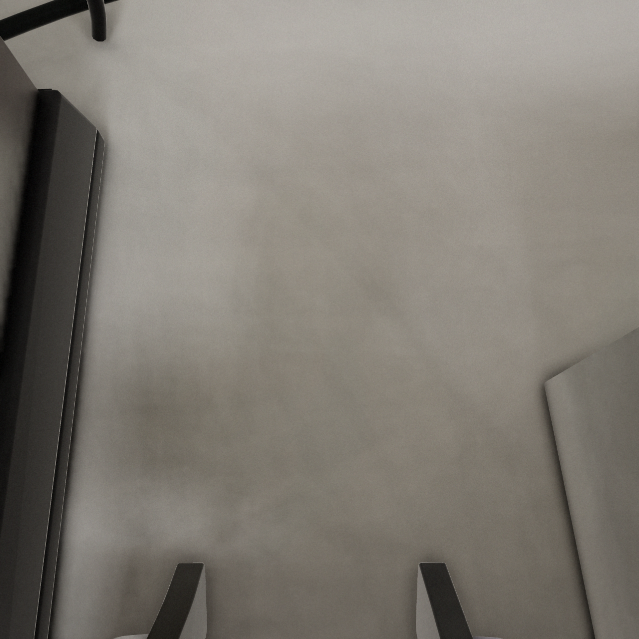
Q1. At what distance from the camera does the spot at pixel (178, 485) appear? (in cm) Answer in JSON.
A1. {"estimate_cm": 20.3}

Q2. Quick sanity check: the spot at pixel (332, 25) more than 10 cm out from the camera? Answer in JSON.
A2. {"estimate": true}

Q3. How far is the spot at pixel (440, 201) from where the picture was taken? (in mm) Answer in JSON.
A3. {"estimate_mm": 234}

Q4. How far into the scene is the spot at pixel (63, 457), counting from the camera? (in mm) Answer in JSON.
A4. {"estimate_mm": 198}

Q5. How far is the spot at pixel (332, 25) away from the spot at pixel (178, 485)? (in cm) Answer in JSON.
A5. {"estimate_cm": 20.2}

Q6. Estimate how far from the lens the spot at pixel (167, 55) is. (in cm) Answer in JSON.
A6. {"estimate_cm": 25.8}

